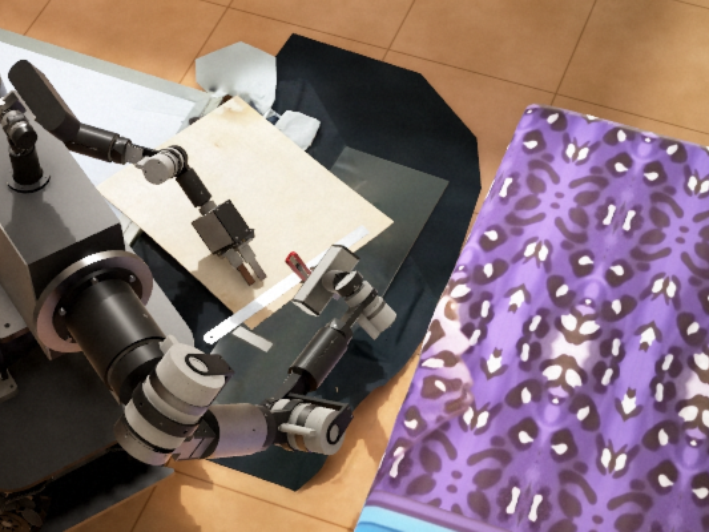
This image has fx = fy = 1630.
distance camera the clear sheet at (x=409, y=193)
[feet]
11.7
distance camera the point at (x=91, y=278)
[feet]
8.3
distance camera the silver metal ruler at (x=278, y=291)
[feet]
11.1
